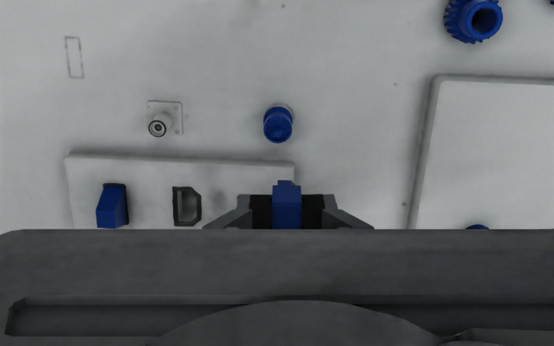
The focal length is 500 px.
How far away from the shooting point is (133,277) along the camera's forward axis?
140 millimetres

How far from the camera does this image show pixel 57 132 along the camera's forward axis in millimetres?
256

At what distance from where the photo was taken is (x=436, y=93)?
0.23 meters

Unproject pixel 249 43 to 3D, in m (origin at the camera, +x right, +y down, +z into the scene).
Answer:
(-0.013, -0.061, 0.237)

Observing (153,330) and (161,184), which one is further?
(161,184)

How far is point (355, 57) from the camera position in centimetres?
23.9

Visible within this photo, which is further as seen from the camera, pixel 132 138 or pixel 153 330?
pixel 132 138

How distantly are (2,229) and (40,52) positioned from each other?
10.4 centimetres

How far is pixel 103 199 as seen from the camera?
250mm

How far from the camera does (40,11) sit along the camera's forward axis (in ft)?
0.76

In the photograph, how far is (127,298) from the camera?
133 mm

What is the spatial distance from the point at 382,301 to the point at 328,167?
0.13 meters

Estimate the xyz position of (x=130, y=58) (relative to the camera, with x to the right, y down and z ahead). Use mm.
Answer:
(-70, -55, 241)

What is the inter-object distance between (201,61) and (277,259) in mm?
127

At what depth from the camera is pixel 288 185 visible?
215 mm

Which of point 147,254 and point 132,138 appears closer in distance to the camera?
point 147,254

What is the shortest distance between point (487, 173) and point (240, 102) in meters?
0.13
